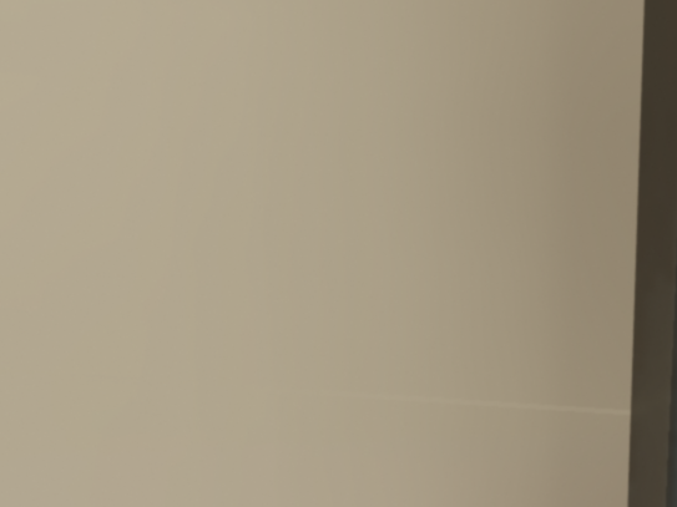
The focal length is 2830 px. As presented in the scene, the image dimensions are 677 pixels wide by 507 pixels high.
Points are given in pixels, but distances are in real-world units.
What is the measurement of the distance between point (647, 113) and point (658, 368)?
4.0 cm

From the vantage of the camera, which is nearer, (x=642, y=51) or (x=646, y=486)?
(x=642, y=51)

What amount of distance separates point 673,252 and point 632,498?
0.061m

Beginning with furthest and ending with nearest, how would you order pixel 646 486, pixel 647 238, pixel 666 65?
pixel 646 486
pixel 647 238
pixel 666 65

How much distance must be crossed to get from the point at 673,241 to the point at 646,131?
1.6 centimetres

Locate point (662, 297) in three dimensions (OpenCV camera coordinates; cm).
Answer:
(4.5, 0.6, 39.2)

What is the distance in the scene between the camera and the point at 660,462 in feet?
1.347

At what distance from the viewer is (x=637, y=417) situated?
41.9cm

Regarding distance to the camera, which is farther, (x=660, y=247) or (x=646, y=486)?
(x=646, y=486)

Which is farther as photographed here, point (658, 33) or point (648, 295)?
point (648, 295)

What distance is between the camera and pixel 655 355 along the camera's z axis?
1.319 ft

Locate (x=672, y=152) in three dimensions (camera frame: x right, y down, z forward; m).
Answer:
(0.044, -0.013, 0.374)

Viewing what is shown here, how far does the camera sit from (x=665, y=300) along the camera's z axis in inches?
15.41

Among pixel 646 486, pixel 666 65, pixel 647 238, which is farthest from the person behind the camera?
pixel 646 486

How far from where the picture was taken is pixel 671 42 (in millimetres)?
365

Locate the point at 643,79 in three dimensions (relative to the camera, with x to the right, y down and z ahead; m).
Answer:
(0.041, -0.024, 0.381)

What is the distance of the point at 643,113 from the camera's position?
1.261ft

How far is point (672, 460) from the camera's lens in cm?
40.5

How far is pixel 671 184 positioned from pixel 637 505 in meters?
0.070

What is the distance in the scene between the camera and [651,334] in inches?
15.83

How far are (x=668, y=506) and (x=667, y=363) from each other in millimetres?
26

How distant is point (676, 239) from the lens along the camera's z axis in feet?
1.247
